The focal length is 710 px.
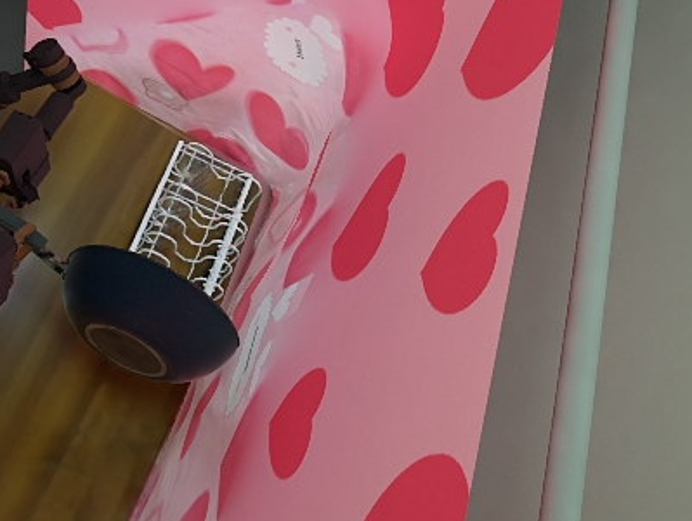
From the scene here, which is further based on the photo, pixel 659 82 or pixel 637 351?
pixel 659 82

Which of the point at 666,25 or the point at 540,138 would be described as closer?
the point at 666,25

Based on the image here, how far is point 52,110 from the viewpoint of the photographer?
115.7cm

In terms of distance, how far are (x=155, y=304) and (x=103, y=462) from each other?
0.425 meters

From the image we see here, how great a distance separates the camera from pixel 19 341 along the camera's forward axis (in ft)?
4.159

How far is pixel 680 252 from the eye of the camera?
0.812 metres

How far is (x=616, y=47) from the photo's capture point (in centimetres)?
58.7

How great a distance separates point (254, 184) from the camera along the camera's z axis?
1.547 meters

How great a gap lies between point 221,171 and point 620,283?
91.2 centimetres

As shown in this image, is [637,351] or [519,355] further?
[519,355]

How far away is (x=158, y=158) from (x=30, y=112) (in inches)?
10.26

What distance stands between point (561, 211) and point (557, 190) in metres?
0.048

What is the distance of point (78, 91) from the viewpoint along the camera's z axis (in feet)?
3.922

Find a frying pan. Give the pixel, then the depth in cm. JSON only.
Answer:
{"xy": [101, 304], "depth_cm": 102.1}

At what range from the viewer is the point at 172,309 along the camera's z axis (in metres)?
1.015

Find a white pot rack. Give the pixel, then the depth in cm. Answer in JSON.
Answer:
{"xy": [229, 235], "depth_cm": 144.8}

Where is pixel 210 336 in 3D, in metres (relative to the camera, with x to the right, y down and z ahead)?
(-0.201, 0.111, 1.056)

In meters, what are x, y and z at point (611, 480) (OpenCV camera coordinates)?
(0.285, 0.235, 0.773)

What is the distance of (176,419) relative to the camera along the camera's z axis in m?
1.344
